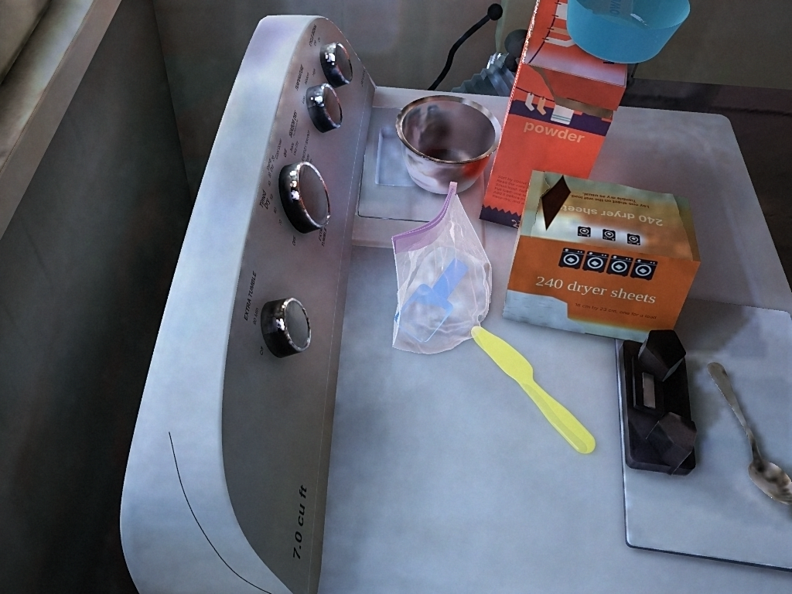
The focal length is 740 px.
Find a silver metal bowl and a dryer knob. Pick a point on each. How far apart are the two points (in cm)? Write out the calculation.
Silver metal bowl: pixel (442, 123), depth ≈ 94.4 cm
Dryer knob: pixel (325, 98), depth ≈ 81.3 cm
Gap in the image plane ≈ 13.6 cm
Depth gap = 94.4 - 81.3 = 13.1 cm
Straight-line distance = sqrt(gap in the image plane^2 + depth gap^2) = sqrt(13.6^2 + 13.1^2) = 18.9 cm
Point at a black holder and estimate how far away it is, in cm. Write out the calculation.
Pixel: (665, 400)
Opposite edges: (653, 330), (663, 472)
Size in pixels = sqrt((663 - 653)^2 + (472 - 330)^2) = 142 px
True size ≈ 14.0 cm
Depth = focal length * true size / size in pixels = 740 * 14.0 / 142 = 73.0 cm
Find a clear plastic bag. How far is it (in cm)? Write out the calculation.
Pixel: (456, 294)
Opposite edges: (441, 209), (442, 351)
Size in pixels = sqrt((442 - 441)^2 + (351 - 209)^2) = 142 px
True size ≈ 14.6 cm
Depth = focal length * true size / size in pixels = 740 * 14.6 / 142 = 76.1 cm
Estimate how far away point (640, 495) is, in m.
0.68
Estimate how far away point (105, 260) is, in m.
0.99
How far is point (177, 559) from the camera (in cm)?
54.7
